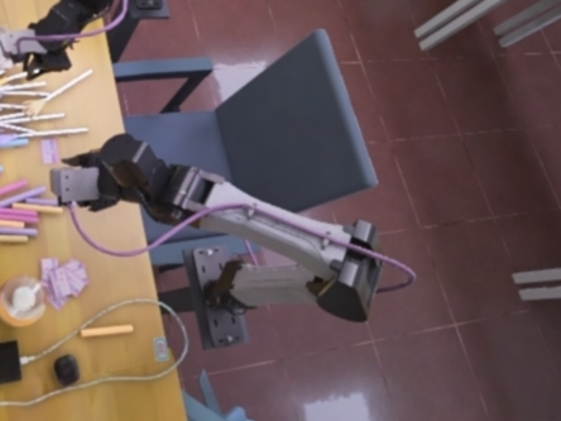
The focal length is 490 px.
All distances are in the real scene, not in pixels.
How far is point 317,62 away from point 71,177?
75.1 cm

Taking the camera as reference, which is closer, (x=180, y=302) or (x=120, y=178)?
(x=120, y=178)

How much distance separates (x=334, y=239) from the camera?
70.4 centimetres

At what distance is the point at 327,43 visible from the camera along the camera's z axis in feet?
4.19

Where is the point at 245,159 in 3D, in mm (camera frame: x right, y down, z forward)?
(-93, -146, 1509)

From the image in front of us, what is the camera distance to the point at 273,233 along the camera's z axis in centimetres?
70.1

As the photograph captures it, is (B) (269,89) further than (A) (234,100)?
No

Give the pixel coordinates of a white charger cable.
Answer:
(22, 360)

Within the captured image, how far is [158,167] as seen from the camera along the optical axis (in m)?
0.71

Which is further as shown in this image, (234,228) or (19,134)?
(19,134)

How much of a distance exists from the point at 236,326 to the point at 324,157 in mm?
464

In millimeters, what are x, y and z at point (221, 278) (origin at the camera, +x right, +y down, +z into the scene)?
(-104, 129, 965)

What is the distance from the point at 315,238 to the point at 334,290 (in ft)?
0.23

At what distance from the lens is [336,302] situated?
0.75m

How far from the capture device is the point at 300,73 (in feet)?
4.34

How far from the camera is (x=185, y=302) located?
46.31 inches

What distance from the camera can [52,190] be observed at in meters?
0.71

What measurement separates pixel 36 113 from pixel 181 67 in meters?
0.49
